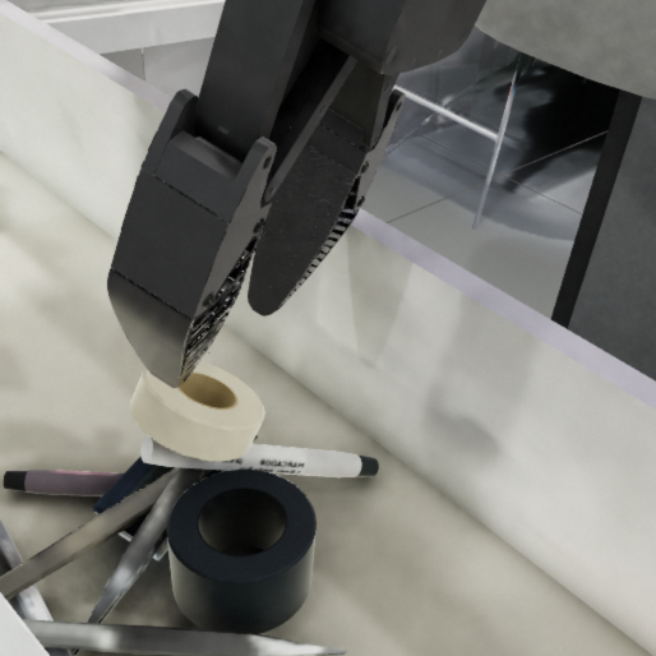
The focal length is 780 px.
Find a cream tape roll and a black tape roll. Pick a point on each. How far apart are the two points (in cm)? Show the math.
Cream tape roll: pixel (195, 410), depth ~ 27.7 cm
Black tape roll: pixel (234, 604), depth ~ 27.6 cm
Difference in the image plane ~ 7.0 cm
Depth difference = 27.7 - 27.6 = 0.1 cm
Distance = sqrt(difference in the image plane**2 + depth difference**2) = sqrt(7.0**2 + 0.1**2) = 7.0 cm
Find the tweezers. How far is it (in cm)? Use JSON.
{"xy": [268, 647], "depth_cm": 28.0}
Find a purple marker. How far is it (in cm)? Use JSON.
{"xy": [32, 481], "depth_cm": 32.1}
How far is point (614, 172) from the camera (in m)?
0.58
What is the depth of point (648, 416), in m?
0.27
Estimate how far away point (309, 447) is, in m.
0.37
